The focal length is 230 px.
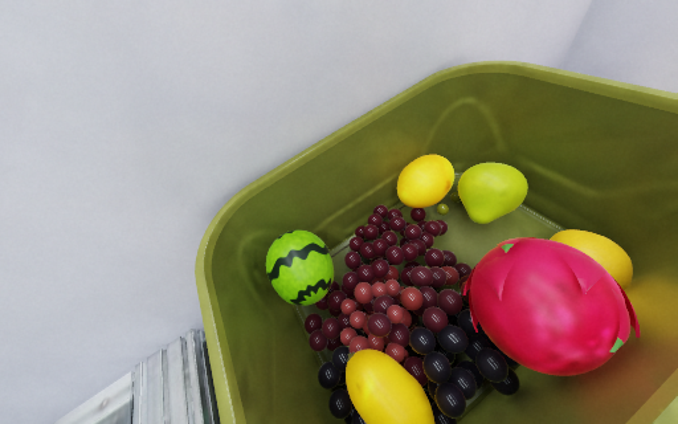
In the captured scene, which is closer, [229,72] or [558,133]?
[229,72]

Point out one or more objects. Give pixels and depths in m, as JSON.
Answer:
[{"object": "green striped watermelon", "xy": [301, 268], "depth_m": 0.225}, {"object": "green fruit", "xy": [484, 195], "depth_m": 0.267}, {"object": "yellow fruit", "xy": [421, 183], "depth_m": 0.296}, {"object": "dark red grapes", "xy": [411, 233], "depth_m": 0.294}, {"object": "red fruit", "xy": [515, 296], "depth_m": 0.145}, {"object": "yellow mango", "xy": [374, 396], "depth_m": 0.176}]

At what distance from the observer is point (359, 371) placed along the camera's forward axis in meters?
0.189

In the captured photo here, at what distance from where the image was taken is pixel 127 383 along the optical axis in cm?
31.9

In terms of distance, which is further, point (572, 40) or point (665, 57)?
point (572, 40)

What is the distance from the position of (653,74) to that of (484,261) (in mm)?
436

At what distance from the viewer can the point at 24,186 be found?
0.525 feet

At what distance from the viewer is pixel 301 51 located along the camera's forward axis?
193mm

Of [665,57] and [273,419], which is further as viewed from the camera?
[665,57]

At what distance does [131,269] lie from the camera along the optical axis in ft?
0.785

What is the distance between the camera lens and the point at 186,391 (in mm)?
300

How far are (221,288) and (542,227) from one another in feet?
1.238

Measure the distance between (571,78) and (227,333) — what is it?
0.365m

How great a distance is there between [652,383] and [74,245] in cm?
38.0

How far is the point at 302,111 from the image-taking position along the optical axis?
8.92 inches

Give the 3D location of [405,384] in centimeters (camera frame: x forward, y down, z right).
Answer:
(18.2, 13.4, 5.2)

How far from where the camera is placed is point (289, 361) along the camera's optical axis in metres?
0.221

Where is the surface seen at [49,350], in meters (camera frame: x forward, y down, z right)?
(0.250, 0.147, -0.308)
